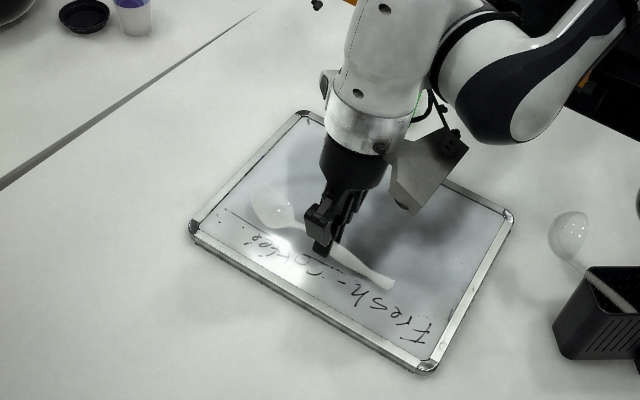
I'm wondering how far the black cup lid seen at column 90, row 10 is from the spot at pixel column 234, row 204. No need to be exact.
=> About 0.51 metres.
I need to know: is the spot at pixel column 301, row 80 over 0.53 metres from the camera? (Y/N)
=> Y.
What's the spatial distance between the clear spoon seen at column 274, row 214 and the spot at pixel column 301, row 80? No need to be exact.
=> About 0.30 metres.
